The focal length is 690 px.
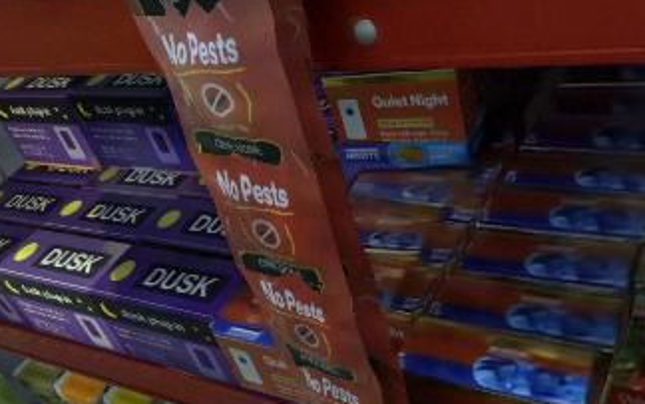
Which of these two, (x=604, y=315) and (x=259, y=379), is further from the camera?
(x=259, y=379)

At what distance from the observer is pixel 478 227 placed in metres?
0.488

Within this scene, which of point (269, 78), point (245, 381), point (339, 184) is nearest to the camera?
point (269, 78)

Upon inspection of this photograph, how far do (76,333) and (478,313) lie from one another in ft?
1.241

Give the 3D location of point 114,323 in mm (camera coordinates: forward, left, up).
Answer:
(561, 173, -101)

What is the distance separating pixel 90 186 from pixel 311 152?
18.83 inches

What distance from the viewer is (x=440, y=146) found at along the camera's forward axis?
54.9cm

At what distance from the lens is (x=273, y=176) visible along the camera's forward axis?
27.8cm

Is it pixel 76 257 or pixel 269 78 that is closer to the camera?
pixel 269 78

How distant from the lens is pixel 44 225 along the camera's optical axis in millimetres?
659

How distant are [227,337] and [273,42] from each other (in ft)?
0.941

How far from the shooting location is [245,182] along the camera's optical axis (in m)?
0.289

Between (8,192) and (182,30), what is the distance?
57.2 cm

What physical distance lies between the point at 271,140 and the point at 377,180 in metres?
0.312

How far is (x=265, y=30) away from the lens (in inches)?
9.38

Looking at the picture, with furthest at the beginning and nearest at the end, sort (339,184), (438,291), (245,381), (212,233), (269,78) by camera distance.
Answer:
(212,233) > (245,381) > (438,291) > (339,184) > (269,78)

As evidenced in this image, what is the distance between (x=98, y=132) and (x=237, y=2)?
0.496m

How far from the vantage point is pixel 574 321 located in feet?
1.311

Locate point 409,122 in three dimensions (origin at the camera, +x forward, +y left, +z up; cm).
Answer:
(54.7, -6.7, 6.2)

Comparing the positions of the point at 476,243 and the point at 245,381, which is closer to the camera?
the point at 476,243

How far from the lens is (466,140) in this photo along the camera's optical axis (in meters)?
0.536

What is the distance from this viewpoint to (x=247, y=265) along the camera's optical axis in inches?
13.03

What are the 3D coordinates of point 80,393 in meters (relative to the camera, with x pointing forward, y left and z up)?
(0.924, 0.334, -0.263)
